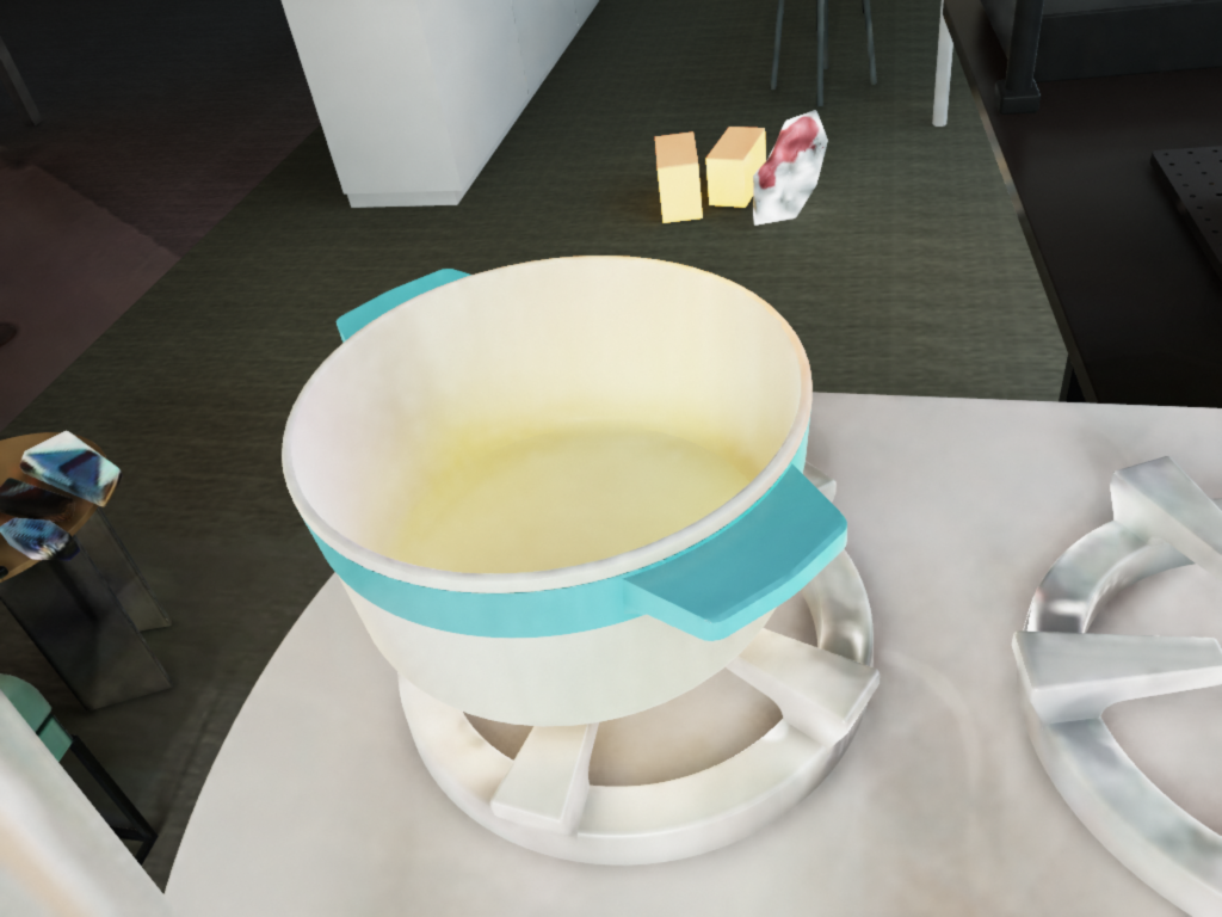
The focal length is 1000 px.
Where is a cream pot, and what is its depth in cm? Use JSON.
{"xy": [656, 528], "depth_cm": 28.2}
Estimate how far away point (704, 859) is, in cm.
23.6
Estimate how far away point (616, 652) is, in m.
0.212
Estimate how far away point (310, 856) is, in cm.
24.9
